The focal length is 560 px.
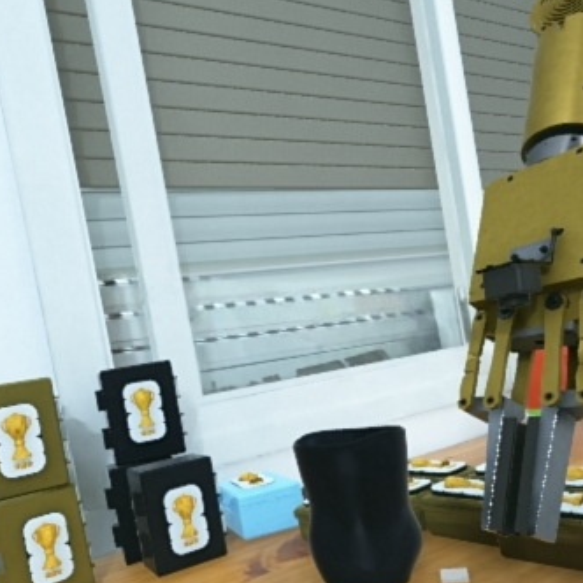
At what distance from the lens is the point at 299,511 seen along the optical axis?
0.616m

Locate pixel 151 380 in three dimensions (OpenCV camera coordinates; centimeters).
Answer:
(-17.5, 11.2, 67.2)

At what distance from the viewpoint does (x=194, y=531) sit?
0.578 metres

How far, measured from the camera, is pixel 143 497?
567 mm

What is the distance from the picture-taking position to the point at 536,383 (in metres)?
1.151

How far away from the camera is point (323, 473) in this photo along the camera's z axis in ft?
1.549

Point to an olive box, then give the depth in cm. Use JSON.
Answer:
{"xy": [4, 432], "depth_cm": 53.2}

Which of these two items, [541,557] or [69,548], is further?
[69,548]

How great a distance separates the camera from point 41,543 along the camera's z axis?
0.517 metres

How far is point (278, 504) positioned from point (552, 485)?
0.429 metres

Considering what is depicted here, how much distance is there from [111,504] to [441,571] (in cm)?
38.4

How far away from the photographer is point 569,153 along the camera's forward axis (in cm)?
39.2

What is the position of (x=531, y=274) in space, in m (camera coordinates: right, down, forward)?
(0.135, -0.005, 0.346)

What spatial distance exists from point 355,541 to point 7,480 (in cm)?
35.7

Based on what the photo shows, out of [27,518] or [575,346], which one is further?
[27,518]

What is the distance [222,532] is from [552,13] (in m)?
0.558

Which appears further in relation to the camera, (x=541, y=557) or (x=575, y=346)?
(x=541, y=557)

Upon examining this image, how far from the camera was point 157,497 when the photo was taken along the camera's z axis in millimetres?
572

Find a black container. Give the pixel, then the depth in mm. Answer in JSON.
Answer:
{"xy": [348, 517], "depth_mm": 469}
